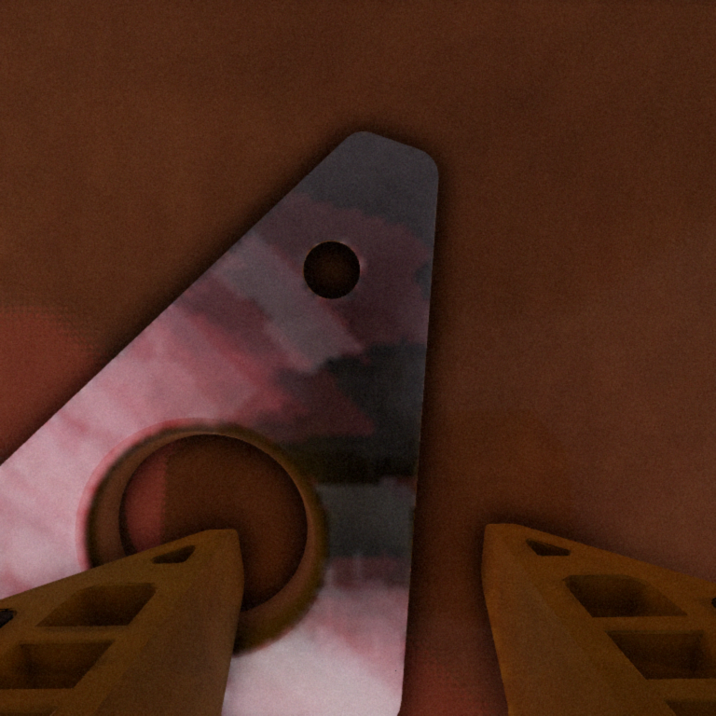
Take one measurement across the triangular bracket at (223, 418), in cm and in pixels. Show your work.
True span ≈ 6.0 cm
Edges: (62, 407), (420, 432)
Span in the image = √((420 - 62)² + (432 - 407)²) = 359 px
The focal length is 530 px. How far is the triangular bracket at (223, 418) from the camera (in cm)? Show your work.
Depth = focal length · true span / span in the image = 530 · 6.0 / 359 = 8.9 cm
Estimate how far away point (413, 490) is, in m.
0.089
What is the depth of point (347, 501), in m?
0.089
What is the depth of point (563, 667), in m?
0.061
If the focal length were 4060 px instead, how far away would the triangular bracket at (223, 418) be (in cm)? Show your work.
Depth = focal length · true span / span in the image = 4060 · 6.0 / 359 = 67.9 cm
